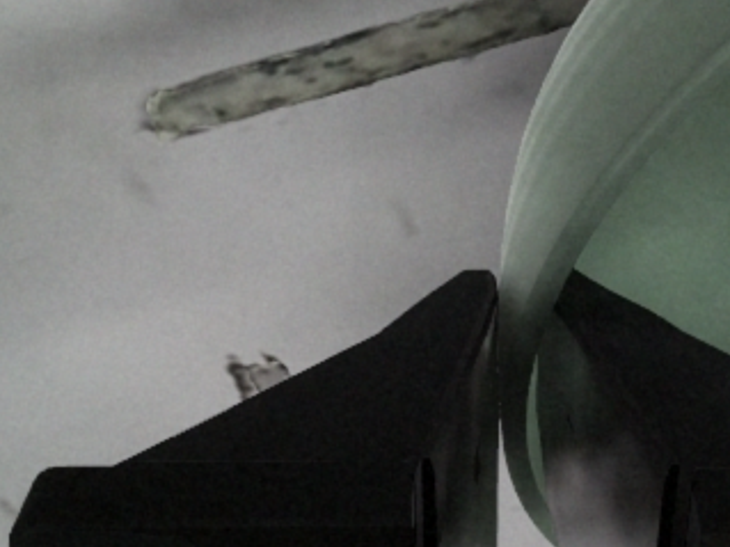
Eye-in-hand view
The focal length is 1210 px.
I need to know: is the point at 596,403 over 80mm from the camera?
yes
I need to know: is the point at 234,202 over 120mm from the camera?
yes
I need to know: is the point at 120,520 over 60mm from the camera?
yes
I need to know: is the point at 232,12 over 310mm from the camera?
no
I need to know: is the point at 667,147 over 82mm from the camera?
yes
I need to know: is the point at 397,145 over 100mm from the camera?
yes
